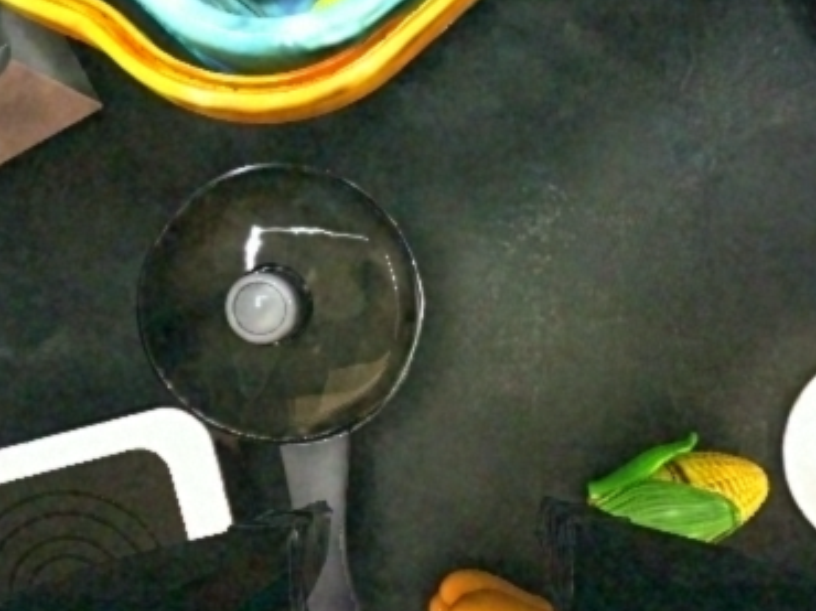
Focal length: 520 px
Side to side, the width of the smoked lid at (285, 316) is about twelve centimetres.
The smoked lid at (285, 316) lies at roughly twenty centimetres from the camera.
